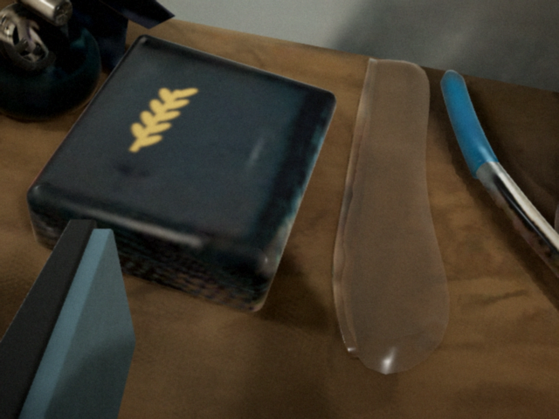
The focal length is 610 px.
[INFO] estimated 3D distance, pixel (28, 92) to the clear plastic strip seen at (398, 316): 15cm
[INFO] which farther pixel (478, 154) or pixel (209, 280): pixel (478, 154)
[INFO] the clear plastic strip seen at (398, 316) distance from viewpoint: 21cm
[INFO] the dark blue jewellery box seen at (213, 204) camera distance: 19cm
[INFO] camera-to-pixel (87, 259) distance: 9cm
